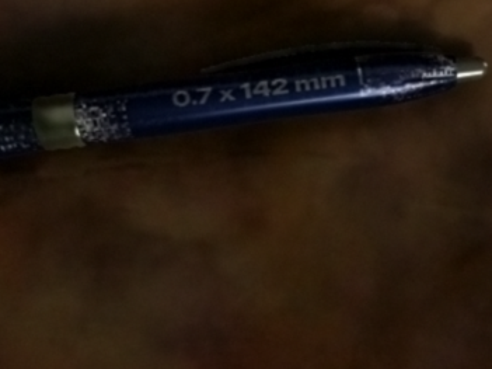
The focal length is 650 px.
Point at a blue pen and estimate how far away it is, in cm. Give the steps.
Position in the image: (175, 105)
Endpoints: (129, 84), (136, 140)
Apparent span = sqrt((136 - 129)^2 + (140 - 84)^2) = 56 px
Actual span ≈ 1.1 cm
Depth = focal length * actual span / apparent span = 650 * 1.1 / 56 = 12.8 cm
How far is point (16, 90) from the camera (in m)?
0.138
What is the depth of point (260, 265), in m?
0.138
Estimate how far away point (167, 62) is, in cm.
14.2
